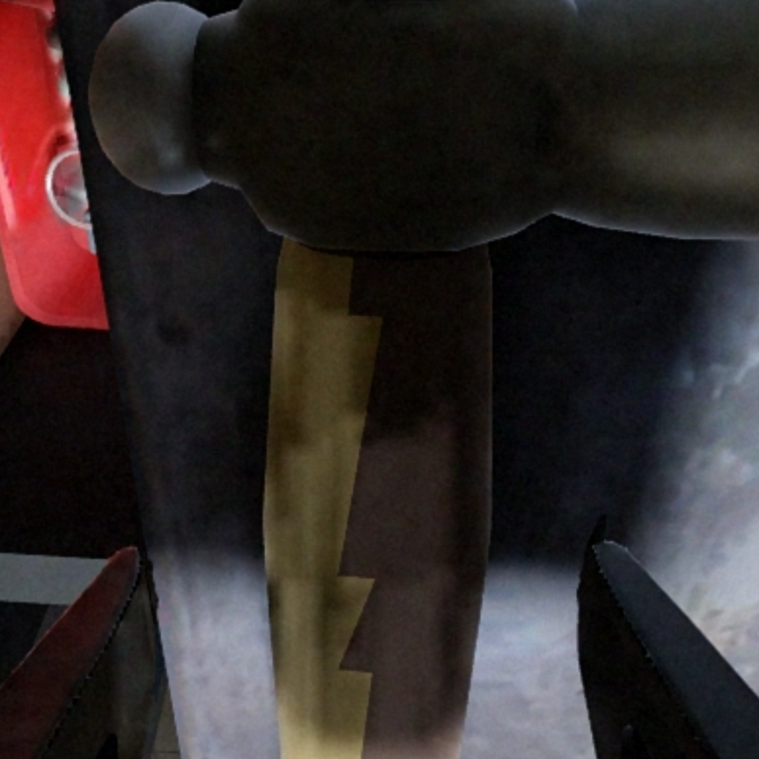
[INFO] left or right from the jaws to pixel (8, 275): left
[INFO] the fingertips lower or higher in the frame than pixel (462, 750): higher
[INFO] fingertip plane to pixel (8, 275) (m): 0.148
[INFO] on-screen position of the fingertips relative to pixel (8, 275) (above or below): below
